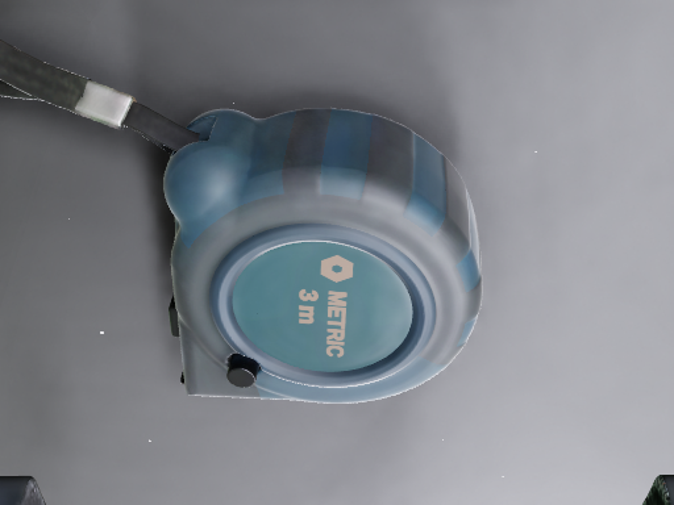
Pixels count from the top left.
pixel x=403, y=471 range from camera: 23.2 centimetres
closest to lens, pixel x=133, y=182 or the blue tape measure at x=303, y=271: the blue tape measure at x=303, y=271
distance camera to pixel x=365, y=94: 15.0 centimetres
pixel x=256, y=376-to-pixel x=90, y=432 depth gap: 6.9 centimetres
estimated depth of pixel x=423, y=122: 15.4 centimetres
